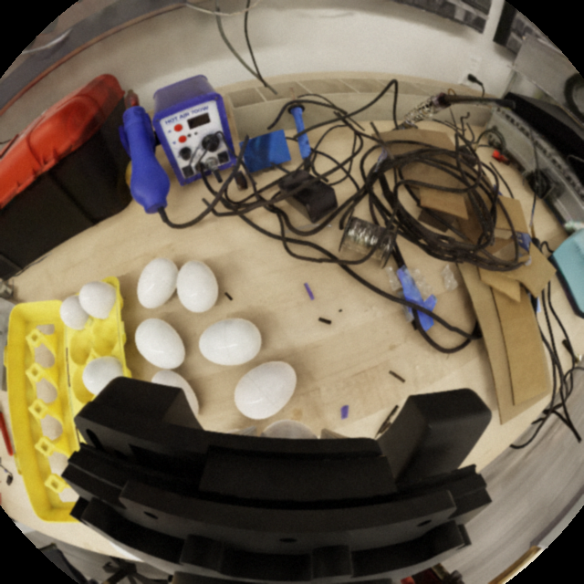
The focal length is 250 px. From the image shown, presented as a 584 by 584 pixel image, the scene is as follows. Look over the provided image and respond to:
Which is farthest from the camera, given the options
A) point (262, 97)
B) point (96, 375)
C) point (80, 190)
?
point (262, 97)

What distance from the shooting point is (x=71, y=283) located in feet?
0.96

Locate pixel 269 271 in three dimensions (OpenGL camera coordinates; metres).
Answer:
(-0.026, 0.024, -0.288)

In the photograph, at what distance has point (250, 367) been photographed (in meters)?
0.24

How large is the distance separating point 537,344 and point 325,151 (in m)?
0.43

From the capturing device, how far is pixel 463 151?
380 millimetres

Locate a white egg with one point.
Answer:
(169, 343)

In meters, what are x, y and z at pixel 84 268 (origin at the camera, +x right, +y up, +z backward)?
(-0.335, 0.038, -0.303)

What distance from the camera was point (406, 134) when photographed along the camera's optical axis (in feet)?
1.21

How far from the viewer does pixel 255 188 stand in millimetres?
316

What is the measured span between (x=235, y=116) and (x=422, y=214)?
0.35 m

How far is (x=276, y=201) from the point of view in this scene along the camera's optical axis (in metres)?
0.24

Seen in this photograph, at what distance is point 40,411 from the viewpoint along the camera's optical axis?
0.533ft

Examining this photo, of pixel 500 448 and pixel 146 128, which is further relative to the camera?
pixel 146 128

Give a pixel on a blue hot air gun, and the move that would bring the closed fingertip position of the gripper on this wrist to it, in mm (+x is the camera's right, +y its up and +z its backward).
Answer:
(150, 196), offset (-176, 209, -122)

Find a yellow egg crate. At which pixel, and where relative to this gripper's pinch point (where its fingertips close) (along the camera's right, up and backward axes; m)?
(109, 340), offset (-0.225, 0.029, -0.107)

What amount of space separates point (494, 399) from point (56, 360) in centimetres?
57.4

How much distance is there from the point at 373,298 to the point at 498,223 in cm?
22.0

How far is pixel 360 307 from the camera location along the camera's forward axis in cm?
26.7

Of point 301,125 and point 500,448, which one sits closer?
point 500,448
